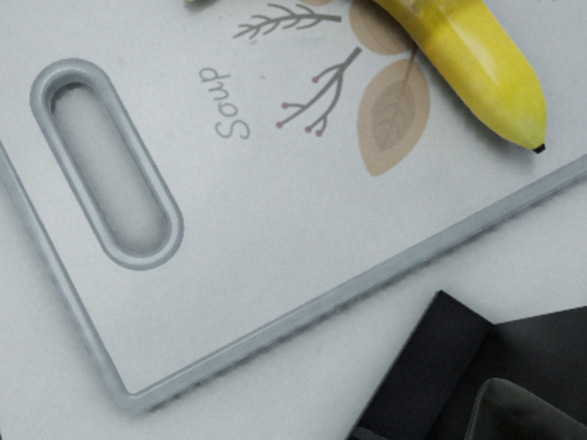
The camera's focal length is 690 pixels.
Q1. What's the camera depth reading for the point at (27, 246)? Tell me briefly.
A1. The point at (27, 246) lies at roughly 32.0 centimeters from the camera.

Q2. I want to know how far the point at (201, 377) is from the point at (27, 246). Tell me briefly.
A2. The real-world distance between the point at (201, 377) and the point at (27, 246) is approximately 10.5 centimeters.

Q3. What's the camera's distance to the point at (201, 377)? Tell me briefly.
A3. The z-distance from the camera to the point at (201, 377) is 30.7 centimeters.

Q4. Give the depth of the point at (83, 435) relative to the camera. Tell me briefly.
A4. The depth of the point at (83, 435) is 30.4 centimeters.

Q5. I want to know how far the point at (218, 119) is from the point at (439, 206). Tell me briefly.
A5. distance from the point at (218, 119) to the point at (439, 206) is roughly 11.5 centimeters

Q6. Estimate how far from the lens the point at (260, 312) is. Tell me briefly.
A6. The z-distance from the camera to the point at (260, 312) is 31.8 centimeters.

